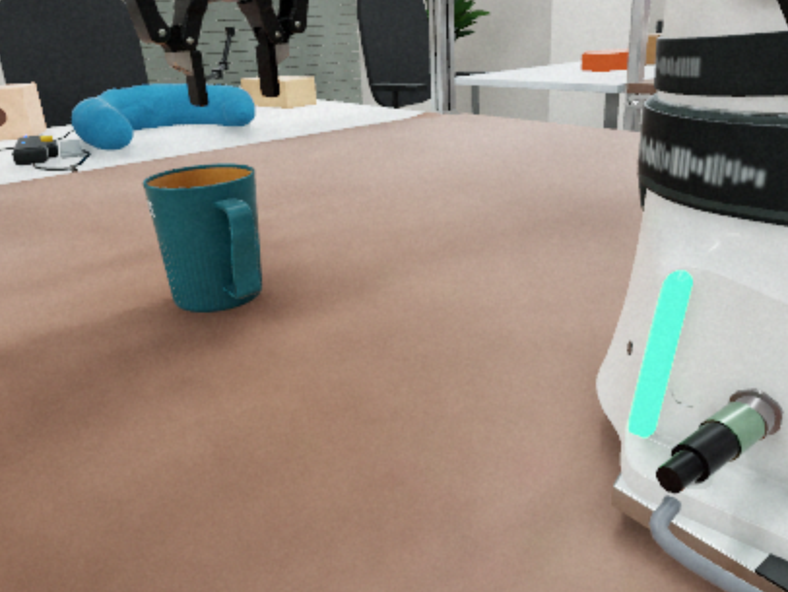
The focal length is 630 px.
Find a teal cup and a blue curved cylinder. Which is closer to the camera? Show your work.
Teal cup: pixel (216, 198), depth ≈ 44.0 cm
Blue curved cylinder: pixel (134, 107), depth ≈ 141.7 cm
Compare the depths: 44.0 < 141.7
Closer: teal cup
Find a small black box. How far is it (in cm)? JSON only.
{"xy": [26, 152], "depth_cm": 111.8}
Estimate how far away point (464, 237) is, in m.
0.601
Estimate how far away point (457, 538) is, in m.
0.253
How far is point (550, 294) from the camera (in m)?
0.469
